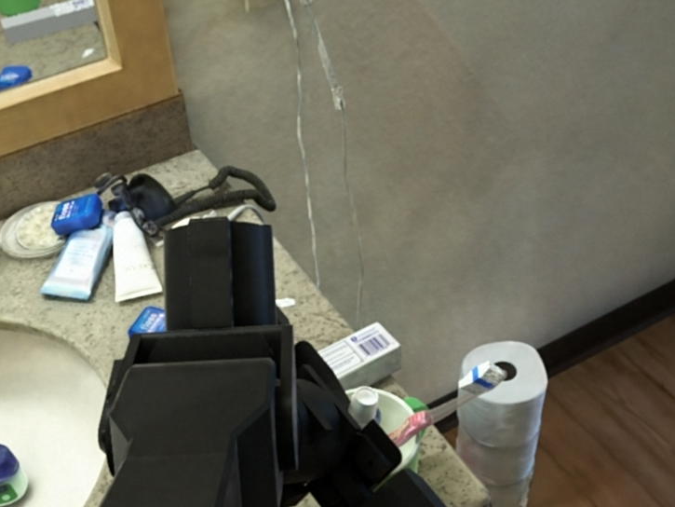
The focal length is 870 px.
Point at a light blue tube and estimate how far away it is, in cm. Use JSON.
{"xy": [82, 277], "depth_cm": 87.6}
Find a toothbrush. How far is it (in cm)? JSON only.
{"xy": [415, 423], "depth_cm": 59.0}
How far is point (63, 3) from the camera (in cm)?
89.2
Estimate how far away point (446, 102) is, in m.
1.233
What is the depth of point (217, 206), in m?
0.962
